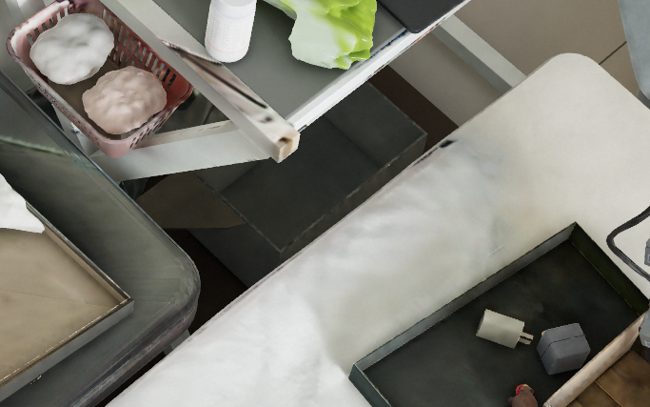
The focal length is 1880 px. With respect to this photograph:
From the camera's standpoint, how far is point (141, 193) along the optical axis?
252.2cm

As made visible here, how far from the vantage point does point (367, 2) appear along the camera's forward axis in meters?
1.994

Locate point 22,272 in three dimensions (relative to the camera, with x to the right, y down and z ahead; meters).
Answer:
(-0.330, 0.075, 2.059)

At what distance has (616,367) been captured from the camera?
6.833 feet

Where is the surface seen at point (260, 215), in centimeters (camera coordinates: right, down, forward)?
(-8.9, 1.7, 258.7)

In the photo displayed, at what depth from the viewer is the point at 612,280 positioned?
2.149m

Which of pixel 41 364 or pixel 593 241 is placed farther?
pixel 593 241

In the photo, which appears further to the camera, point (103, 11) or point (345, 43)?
point (103, 11)

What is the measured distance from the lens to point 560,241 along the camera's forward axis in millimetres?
2170

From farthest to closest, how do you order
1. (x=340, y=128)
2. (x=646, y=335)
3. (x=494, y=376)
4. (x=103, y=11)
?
(x=340, y=128), (x=103, y=11), (x=494, y=376), (x=646, y=335)

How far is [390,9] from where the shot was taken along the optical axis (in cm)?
202.5

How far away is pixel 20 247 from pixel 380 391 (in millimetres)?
427

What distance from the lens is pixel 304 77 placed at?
77.74 inches

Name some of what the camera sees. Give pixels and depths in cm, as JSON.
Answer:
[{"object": "white plug charger", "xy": [490, 324], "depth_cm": 206.0}, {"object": "white tub", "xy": [222, 46], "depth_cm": 194.8}]

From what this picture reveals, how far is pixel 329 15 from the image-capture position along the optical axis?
196.0 centimetres

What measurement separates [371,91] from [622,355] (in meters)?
0.615

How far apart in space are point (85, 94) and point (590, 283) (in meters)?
0.615

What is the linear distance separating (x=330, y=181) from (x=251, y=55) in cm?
66.4
